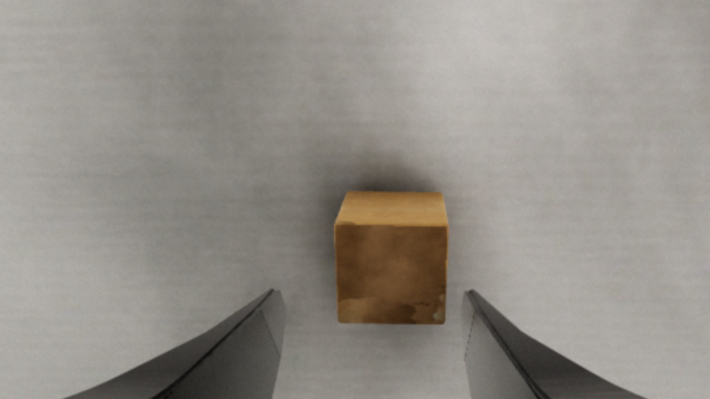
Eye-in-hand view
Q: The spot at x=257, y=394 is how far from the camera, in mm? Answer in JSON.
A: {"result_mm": 125}
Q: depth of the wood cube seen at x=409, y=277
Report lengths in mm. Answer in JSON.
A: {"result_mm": 138}
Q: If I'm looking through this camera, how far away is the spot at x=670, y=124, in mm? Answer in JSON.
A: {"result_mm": 148}
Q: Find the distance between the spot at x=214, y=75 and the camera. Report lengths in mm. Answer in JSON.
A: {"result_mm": 157}
